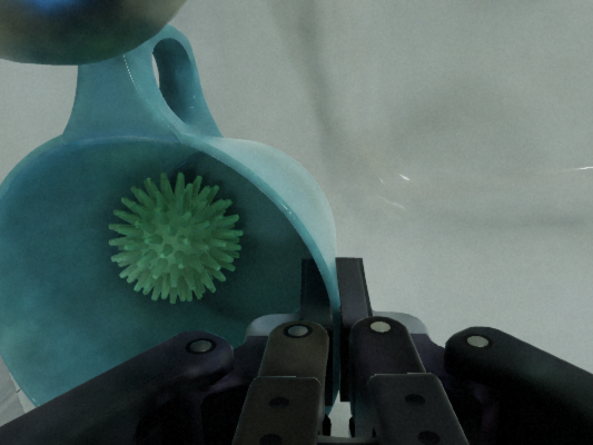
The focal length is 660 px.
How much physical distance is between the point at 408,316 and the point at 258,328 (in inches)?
1.33

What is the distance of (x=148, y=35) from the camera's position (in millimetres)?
95

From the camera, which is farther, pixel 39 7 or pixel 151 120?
pixel 151 120

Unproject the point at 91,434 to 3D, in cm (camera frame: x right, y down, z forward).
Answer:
(-3.2, 3.4, 10.5)

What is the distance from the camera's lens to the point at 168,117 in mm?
145

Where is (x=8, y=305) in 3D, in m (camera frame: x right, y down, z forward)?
(-0.078, 0.022, 0.181)

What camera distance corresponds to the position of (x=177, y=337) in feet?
0.42

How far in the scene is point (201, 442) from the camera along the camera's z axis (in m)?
0.13

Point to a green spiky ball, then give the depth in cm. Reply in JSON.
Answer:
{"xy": [184, 241], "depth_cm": 18.5}

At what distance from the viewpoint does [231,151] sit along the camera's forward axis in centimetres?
14.9

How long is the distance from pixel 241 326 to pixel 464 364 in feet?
0.38

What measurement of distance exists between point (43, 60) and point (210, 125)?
0.270ft

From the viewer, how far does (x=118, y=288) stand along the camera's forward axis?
0.21 m

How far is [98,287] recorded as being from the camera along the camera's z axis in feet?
0.67

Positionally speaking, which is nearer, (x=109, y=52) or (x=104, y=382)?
(x=109, y=52)

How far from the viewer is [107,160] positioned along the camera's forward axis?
179mm

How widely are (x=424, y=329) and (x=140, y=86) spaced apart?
8.0cm

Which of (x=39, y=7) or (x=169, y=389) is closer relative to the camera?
(x=39, y=7)
